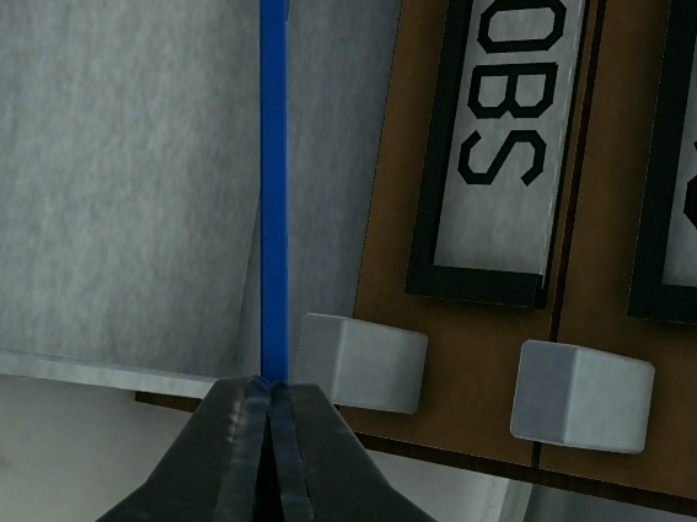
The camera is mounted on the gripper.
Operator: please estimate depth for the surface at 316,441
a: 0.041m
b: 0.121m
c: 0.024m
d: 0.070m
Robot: b
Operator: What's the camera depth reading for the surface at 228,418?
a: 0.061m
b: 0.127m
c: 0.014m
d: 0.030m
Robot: b
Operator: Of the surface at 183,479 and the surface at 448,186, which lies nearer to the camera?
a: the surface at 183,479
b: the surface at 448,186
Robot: a
